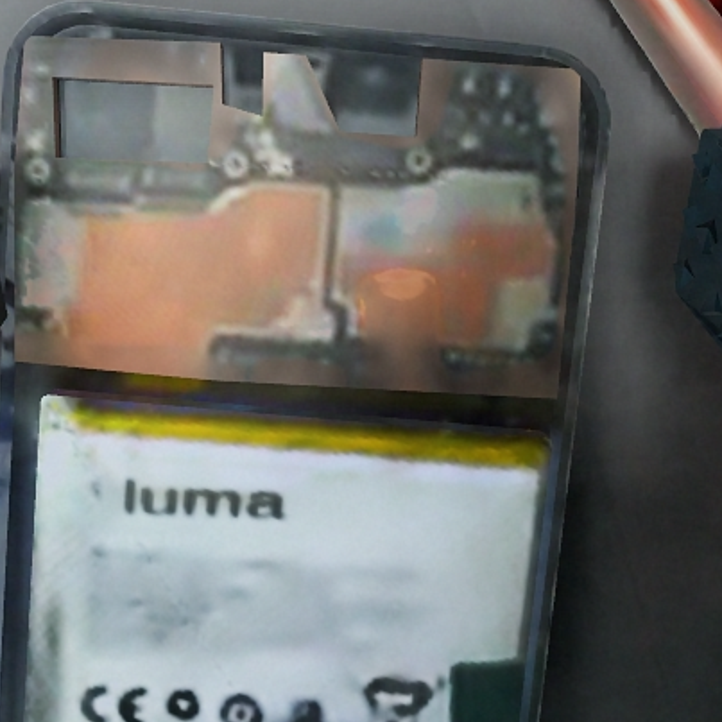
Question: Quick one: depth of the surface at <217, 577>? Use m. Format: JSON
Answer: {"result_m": 0.11}

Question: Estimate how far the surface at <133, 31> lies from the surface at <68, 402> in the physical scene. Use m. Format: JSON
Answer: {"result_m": 0.05}

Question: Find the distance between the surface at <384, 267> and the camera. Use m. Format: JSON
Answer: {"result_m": 0.11}

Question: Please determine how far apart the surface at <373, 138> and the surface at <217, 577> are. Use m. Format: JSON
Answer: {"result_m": 0.06}

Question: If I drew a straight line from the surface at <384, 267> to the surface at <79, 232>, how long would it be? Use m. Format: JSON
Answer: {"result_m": 0.04}

